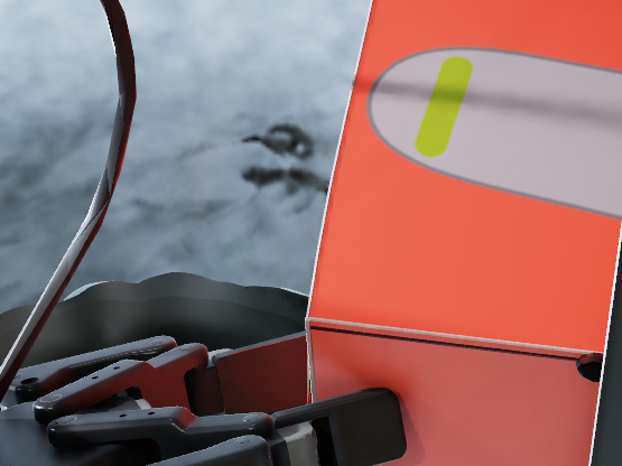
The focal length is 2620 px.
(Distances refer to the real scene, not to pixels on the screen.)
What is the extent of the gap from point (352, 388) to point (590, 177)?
0.094 meters

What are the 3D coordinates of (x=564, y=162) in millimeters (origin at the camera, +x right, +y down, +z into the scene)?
(75, -21, 777)

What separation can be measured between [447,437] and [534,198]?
7.7 cm

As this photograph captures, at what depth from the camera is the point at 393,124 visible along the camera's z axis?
786mm

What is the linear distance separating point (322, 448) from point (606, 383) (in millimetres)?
108

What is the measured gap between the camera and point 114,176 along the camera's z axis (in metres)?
0.821

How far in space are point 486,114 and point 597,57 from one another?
1.60 inches

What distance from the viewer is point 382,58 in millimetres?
801

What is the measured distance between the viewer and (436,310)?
0.748 metres

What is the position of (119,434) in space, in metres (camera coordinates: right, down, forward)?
(-0.056, 0.058, 0.762)

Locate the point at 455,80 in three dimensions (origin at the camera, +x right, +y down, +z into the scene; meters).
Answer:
(0.044, -0.046, 0.795)

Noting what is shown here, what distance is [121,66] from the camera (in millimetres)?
801

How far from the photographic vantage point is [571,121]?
78.5cm

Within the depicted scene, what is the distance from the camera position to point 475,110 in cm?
78.9

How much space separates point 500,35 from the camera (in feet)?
2.640

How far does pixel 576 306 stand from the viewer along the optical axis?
74.8 cm

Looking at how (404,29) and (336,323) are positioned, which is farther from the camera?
(404,29)

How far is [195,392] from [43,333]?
345 millimetres

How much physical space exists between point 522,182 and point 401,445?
85mm
